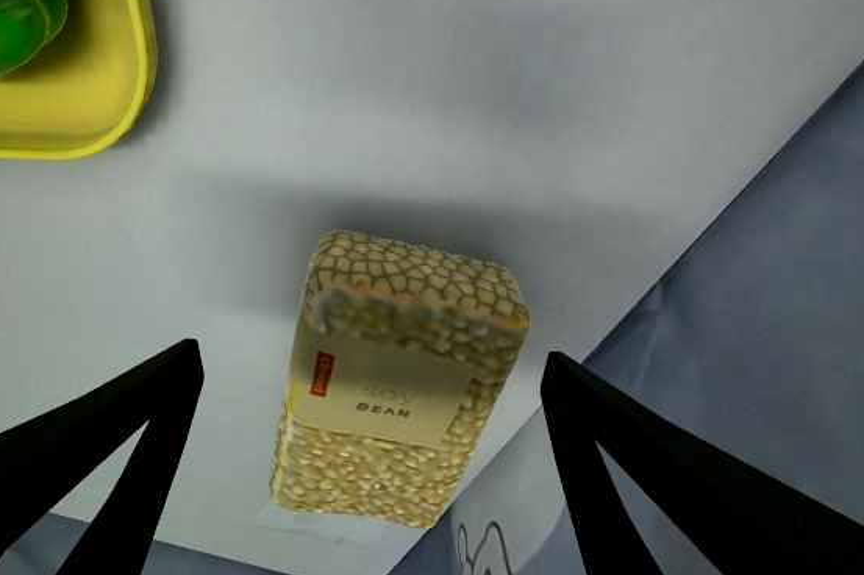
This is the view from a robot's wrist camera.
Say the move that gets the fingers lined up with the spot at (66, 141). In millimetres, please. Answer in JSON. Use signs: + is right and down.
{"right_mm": -118, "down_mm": -37}
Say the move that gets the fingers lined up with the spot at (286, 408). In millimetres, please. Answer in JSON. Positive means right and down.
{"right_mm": -39, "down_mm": 76}
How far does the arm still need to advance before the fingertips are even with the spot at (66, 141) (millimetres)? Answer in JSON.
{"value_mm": 74}
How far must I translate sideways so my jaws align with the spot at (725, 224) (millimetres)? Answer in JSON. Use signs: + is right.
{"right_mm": 151}
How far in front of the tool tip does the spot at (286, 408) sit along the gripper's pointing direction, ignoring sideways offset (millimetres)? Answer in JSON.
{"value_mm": 51}
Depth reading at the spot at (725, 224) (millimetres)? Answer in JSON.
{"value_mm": 191}
